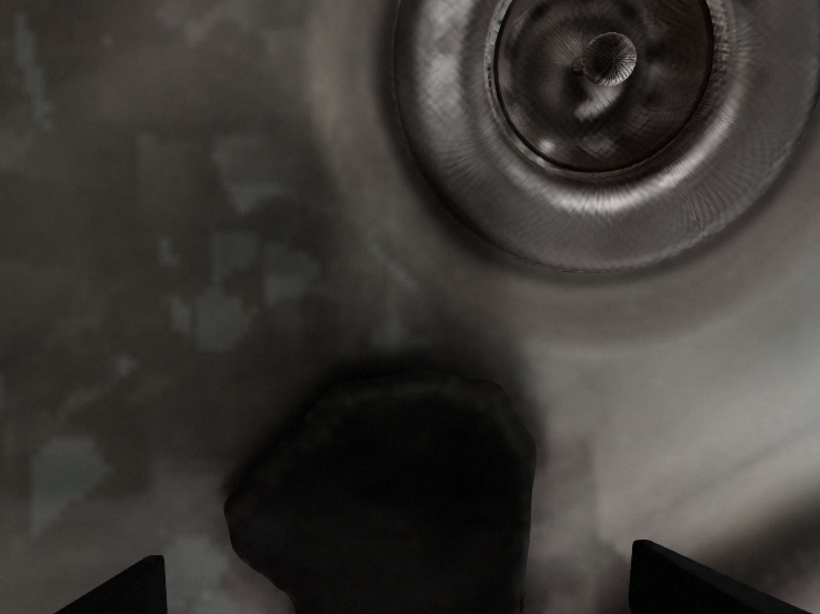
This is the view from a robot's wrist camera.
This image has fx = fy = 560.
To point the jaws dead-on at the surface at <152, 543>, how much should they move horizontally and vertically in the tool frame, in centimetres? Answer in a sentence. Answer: To line the gripper up with the surface at <152, 543> in its own frame, it should move 5.7 cm to the left and 1.2 cm down.
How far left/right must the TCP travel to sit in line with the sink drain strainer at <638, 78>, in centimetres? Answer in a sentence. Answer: With respect to the gripper tips, the lateral displacement of the sink drain strainer at <638, 78> is 6.0 cm to the right.
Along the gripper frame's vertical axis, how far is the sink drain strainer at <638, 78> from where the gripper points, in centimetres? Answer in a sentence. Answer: The gripper's vertical error to the sink drain strainer at <638, 78>, expressed in its own frame, is 9.9 cm up.
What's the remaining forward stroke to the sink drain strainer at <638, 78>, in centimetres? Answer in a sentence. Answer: The approach depth from the fingertips to the sink drain strainer at <638, 78> is about 4.3 cm.
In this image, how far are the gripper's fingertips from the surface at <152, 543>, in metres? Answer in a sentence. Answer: The separation between the fingertips and the surface at <152, 543> measures 0.064 m.
